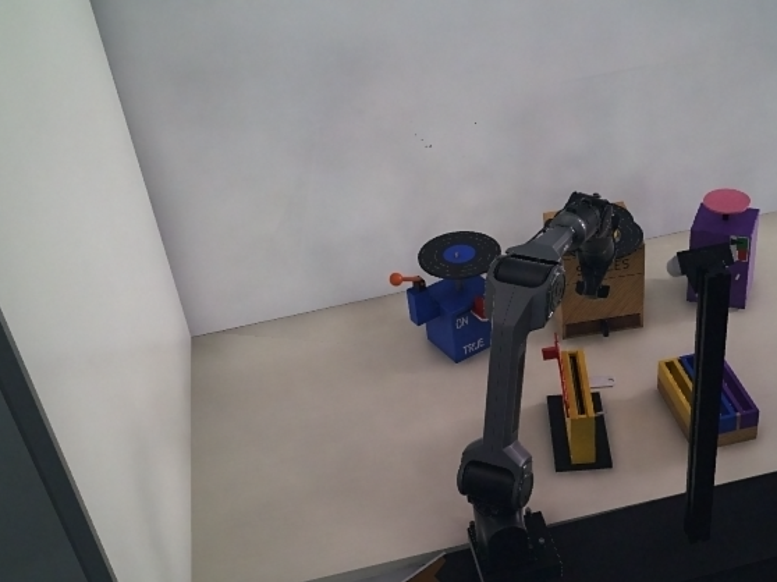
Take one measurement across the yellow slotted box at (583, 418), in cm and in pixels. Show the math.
Physical size ≈ 20.3 cm
Opposite edges: (577, 350), (588, 470)
Size in the image = √((588 - 577)² + (470 - 350)²) = 121 px
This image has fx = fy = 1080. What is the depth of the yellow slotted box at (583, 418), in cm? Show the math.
Distance = focal length · physical size / size in the image = 1080 · 20.3 / 121 = 181.2 cm
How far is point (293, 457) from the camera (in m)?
1.840
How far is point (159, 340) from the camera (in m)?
1.771
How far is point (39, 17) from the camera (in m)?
1.351
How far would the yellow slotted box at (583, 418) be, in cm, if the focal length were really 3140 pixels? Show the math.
Distance = focal length · physical size / size in the image = 3140 · 20.3 / 121 = 526.8 cm
